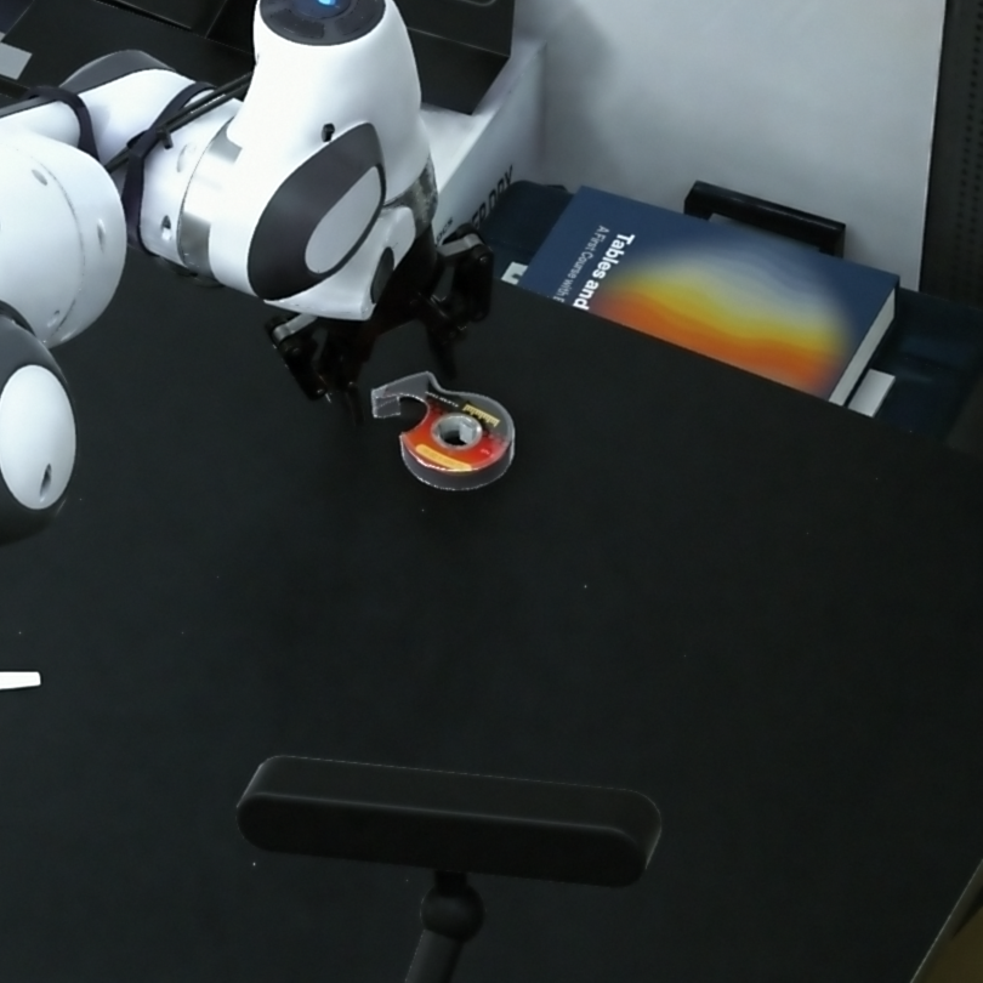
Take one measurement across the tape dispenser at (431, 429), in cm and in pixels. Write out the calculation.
Physical size ≈ 9.4 cm
Edges: (372, 404), (510, 463)
Size in pixels = √((510 - 372)² + (463 - 404)²) = 150 px
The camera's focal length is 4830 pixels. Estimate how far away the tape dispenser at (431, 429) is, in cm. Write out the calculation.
Depth = focal length × physical size / size in pixels = 4830 × 9.4 / 150 = 302.7 cm
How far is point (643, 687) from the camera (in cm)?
276.0
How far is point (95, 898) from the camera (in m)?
2.670
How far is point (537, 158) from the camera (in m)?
3.513
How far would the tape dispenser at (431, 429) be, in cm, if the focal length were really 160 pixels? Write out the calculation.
Depth = focal length × physical size / size in pixels = 160 × 9.4 / 150 = 10.0 cm
